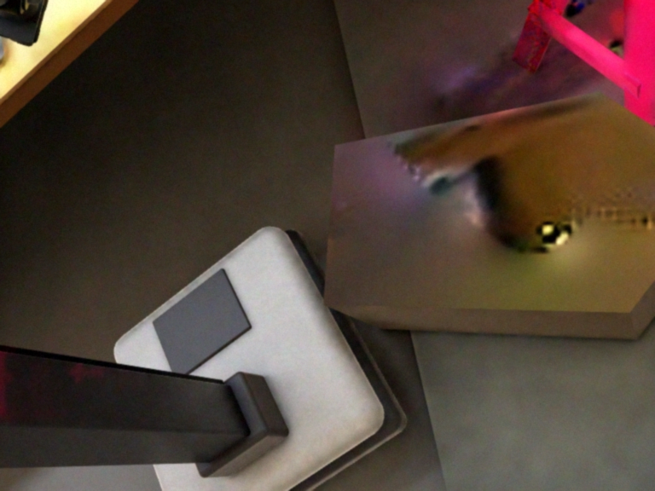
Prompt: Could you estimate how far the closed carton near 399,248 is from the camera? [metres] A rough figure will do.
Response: approximately 1.1 m

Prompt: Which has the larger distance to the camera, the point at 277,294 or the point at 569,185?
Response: the point at 277,294

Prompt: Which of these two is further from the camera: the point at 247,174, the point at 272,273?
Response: the point at 247,174

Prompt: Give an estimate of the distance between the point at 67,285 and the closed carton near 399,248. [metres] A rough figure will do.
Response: approximately 1.1 m

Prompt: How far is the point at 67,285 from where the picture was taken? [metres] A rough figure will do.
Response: approximately 1.8 m

